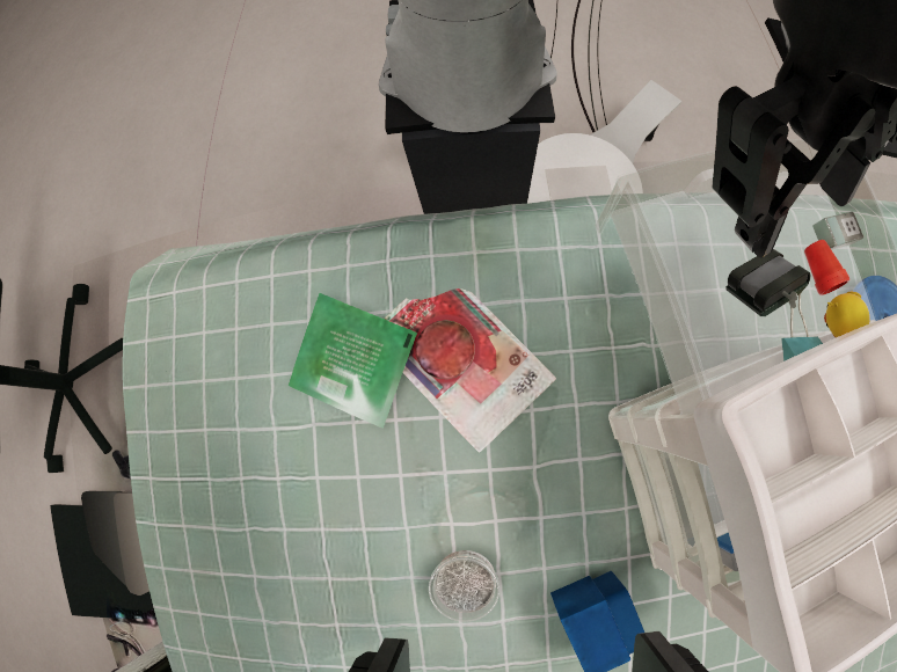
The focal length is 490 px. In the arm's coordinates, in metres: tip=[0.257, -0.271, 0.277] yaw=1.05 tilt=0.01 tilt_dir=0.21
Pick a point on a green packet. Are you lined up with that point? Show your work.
Green packet: pixel (366, 363)
Spot straight below the gripper: (499, 506)
Error right in the image ~ -0.115 m
Error up in the image ~ 0.124 m
Image right, in the arm's axes = (cos(yaw), sin(yaw)) = (cos(1.05), sin(1.05)) = (0.498, 0.867)
Image up, in the arm's axes = (-sin(yaw), cos(yaw)) = (-0.867, 0.498)
Move = error right * image right + error up * image up = -0.115 * (0.498, 0.867) + 0.124 * (-0.867, 0.498) = (-0.165, -0.038) m
Target = tip + move = (0.257, -0.271) + (-0.165, -0.038) = (0.092, -0.309) m
Distance to move = sqrt((-0.165)**2 + (-0.038)**2) = 0.169 m
Lined up (within 0.02 m)? 0.169 >= 0.02, so no
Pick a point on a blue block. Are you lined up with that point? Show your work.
Blue block: pixel (604, 638)
Spot straight below the gripper: (499, 506)
Error right in the image ~ 0.081 m
Error up in the image ~ -0.100 m
Image right, in the arm's axes = (cos(yaw), sin(yaw)) = (cos(1.05), sin(1.05)) = (0.498, 0.867)
Image up, in the arm's axes = (-sin(yaw), cos(yaw)) = (-0.867, 0.498)
Move = error right * image right + error up * image up = 0.081 * (0.498, 0.867) + (-0.100) * (-0.867, 0.498) = (0.127, 0.020) m
Target = tip + move = (0.257, -0.271) + (0.127, 0.020) = (0.384, -0.251) m
Distance to move = sqrt(0.127**2 + 0.020**2) = 0.129 m
Lined up (within 0.02 m)? 0.129 >= 0.02, so no
